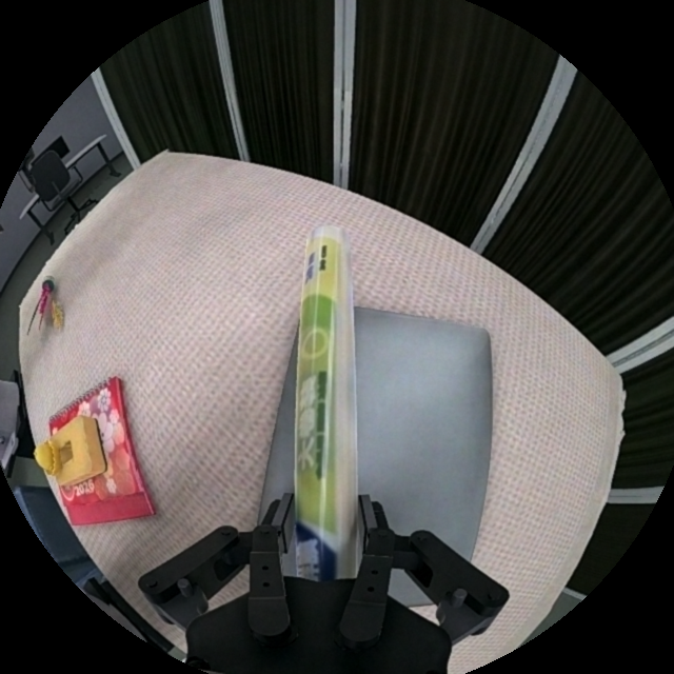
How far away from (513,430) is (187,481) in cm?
35.0

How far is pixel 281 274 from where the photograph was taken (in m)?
0.289

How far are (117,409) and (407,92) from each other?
0.913m

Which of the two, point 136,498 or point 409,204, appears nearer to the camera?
point 136,498

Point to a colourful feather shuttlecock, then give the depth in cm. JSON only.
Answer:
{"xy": [59, 319], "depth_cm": 26.4}

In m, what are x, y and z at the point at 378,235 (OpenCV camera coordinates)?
(0.057, -0.139, 0.317)

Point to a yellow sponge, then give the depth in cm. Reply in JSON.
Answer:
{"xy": [86, 461], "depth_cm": 15.0}

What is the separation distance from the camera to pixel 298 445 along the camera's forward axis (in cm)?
13.2

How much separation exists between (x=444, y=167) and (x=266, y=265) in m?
0.677

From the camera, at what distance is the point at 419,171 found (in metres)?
0.650

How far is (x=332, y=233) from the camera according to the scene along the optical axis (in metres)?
0.186

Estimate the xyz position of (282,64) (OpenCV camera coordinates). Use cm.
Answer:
(-18.0, -90.4, 44.8)

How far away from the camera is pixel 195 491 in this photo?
7.40 inches

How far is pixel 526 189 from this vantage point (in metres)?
0.474

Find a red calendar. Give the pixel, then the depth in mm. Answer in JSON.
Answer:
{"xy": [113, 494], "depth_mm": 161}

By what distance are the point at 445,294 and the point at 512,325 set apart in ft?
0.331

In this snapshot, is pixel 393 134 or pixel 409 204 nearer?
pixel 393 134

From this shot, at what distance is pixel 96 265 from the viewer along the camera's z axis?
0.317 metres

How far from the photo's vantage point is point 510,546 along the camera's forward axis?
0.156m

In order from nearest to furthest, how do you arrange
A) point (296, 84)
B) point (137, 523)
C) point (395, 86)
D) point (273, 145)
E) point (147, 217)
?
1. point (137, 523)
2. point (147, 217)
3. point (395, 86)
4. point (296, 84)
5. point (273, 145)
